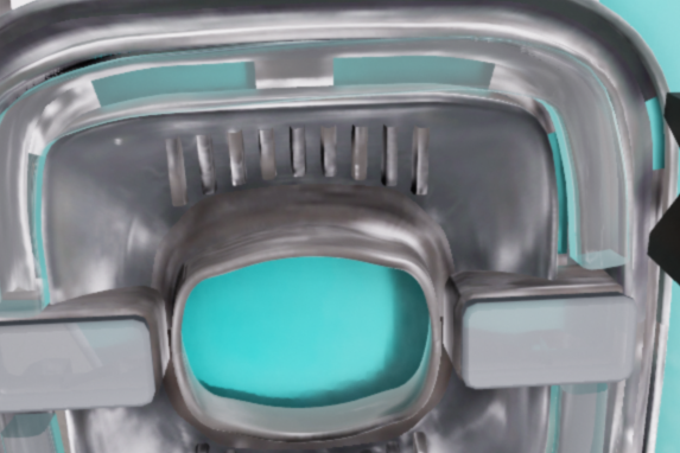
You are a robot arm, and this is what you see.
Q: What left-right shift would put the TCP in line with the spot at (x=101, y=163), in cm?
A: 3.4 centimetres to the left
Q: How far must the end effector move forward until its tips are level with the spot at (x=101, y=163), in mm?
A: 29 millimetres
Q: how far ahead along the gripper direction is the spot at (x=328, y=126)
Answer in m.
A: 0.028 metres
